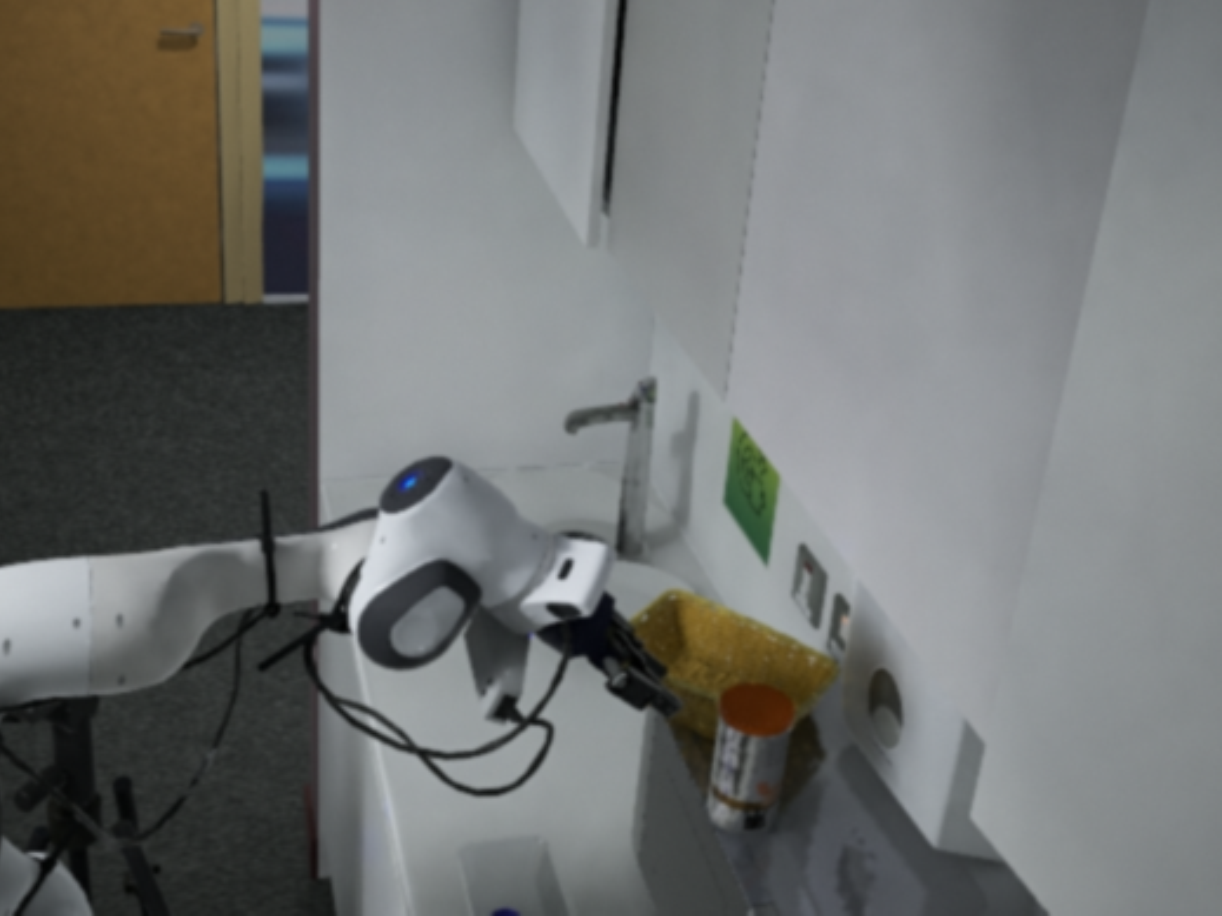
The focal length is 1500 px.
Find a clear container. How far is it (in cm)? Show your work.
Position in the image: (535, 865)
Opposite edges: (456, 873), (562, 873)
Apparent span = 562 − 456 = 106 px
Actual span ≈ 12.6 cm
Distance from the camera = focal length × actual span / apparent span = 1500 × 12.6 / 106 = 178.3 cm
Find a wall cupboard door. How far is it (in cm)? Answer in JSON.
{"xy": [568, 128], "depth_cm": 199.2}
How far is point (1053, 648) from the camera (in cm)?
87.7
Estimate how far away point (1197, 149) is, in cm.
74.0
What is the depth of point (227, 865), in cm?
296.8
